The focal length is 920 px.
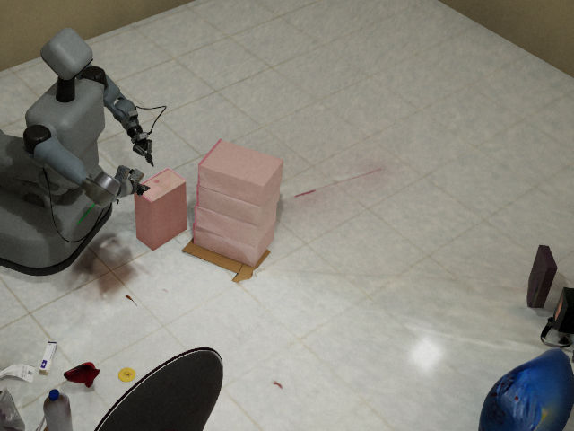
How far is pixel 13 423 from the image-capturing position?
128.77 inches

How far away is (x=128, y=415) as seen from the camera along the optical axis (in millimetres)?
2434

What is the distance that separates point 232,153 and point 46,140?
0.826m

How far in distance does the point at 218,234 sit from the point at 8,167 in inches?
36.09

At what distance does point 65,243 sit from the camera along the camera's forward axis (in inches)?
150.36

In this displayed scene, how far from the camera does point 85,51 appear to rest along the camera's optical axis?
11.063ft

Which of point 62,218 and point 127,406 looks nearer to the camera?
point 127,406

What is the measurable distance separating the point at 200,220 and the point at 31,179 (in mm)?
724

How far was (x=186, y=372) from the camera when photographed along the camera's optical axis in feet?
8.237

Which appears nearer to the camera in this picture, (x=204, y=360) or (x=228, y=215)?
(x=204, y=360)

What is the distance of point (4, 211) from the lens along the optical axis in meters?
3.811

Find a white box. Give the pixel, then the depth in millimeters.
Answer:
(53, 347), 3632 millimeters

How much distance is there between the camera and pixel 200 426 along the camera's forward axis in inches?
105.35

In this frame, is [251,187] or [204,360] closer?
[204,360]

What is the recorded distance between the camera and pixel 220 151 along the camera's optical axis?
3883 millimetres

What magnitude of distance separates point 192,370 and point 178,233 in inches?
66.65

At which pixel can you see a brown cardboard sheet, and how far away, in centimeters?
[240,269], 402.1 centimeters

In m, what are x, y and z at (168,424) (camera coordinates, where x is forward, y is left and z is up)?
(2.532, 0.326, -0.572)

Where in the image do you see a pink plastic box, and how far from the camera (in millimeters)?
(157, 221), 3994 millimeters

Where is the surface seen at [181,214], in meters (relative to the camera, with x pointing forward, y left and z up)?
(4.106, 0.469, 0.006)
